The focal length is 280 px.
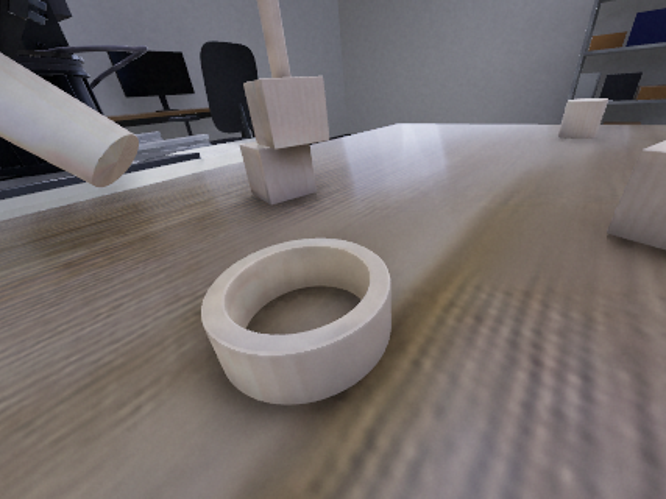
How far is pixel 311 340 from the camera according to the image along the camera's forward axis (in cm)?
4.8

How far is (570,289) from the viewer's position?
7.2cm

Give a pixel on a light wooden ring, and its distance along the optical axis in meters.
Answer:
(269, 365), 0.048 meters

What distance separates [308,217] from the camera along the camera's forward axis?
13.7cm

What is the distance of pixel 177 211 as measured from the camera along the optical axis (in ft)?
0.539

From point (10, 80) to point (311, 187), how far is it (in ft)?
0.403

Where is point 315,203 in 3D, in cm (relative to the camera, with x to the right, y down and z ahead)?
(-0.8, -2.6, 15.3)

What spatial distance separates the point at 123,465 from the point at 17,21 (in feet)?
0.631

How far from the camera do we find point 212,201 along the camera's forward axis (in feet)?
0.568

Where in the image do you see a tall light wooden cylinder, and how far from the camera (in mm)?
(86,141), 122 mm

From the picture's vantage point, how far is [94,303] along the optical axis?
9.3cm

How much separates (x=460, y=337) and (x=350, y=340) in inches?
1.20

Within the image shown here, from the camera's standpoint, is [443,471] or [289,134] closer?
[443,471]

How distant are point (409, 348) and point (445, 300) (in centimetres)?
2.0

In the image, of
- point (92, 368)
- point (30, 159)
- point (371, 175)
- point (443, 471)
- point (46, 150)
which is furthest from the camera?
point (30, 159)

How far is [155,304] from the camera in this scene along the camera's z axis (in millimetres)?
89

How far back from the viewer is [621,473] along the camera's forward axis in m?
0.038

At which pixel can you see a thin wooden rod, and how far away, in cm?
(278,46), 12.7 cm

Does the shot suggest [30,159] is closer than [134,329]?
No

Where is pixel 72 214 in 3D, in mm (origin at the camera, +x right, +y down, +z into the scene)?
(-152, -21, 178)
